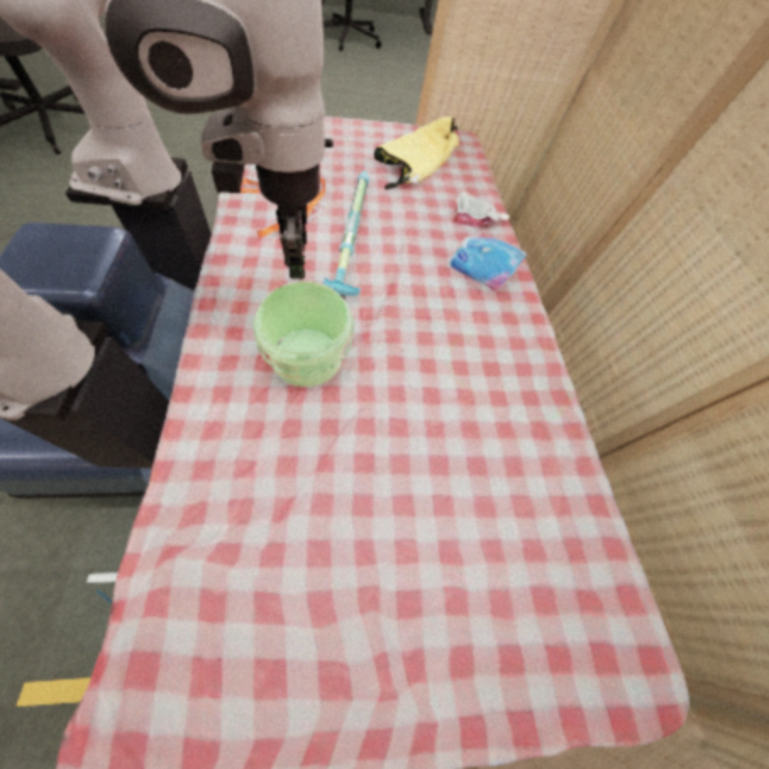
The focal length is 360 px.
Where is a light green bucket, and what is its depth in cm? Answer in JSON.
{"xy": [309, 358], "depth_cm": 52.4}
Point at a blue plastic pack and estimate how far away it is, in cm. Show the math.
Location: (492, 268)
Edge pixels: (461, 245), (513, 273)
Size in the image = √((513 - 461)² + (273 - 245)²) = 59 px
Real size ≈ 12.5 cm
Depth = focal length · real size / size in the image = 360 · 12.5 / 59 = 76.3 cm
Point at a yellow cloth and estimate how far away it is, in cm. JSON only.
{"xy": [407, 151], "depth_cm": 100.4}
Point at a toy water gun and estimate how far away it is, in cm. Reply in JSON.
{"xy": [337, 285], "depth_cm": 73.1}
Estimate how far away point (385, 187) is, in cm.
94.2
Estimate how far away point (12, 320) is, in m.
0.464
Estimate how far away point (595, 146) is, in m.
1.027
